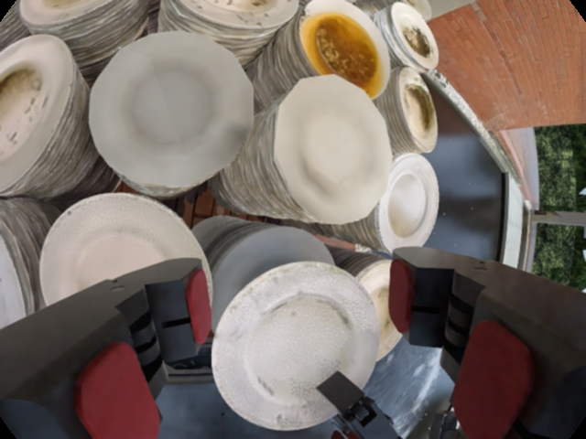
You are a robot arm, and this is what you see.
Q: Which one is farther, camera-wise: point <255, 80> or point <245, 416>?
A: point <255, 80>
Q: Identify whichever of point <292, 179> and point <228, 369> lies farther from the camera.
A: point <292, 179>
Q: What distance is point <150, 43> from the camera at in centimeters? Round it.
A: 23 cm
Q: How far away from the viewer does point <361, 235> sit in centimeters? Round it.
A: 51 cm
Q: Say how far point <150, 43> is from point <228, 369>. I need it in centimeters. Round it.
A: 43 cm
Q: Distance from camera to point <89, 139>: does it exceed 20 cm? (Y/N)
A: Y
